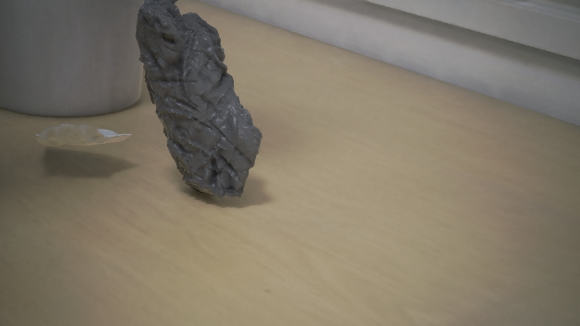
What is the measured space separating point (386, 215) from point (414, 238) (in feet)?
0.18

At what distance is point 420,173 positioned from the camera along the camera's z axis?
114.5cm

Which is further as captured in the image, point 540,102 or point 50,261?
point 540,102

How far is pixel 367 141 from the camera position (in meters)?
1.24

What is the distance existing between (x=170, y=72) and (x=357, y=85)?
0.50 metres

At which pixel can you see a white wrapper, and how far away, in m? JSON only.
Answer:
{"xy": [77, 133], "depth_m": 1.043}

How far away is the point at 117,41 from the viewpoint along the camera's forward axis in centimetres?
124.0

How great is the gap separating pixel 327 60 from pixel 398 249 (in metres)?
0.66

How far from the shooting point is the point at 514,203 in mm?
1079

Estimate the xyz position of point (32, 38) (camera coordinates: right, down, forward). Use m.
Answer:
(-0.281, -0.136, 1.205)

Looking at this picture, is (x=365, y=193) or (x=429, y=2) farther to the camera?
(x=429, y=2)

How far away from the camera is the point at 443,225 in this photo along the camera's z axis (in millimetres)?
1014

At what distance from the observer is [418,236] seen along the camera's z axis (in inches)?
38.78

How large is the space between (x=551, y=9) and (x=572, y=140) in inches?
6.52

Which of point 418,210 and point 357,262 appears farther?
point 418,210

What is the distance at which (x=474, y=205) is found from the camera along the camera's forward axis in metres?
1.07

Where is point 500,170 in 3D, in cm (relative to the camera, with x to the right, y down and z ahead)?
(22.3, 0.8, 116.8)

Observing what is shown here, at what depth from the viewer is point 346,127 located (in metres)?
1.28
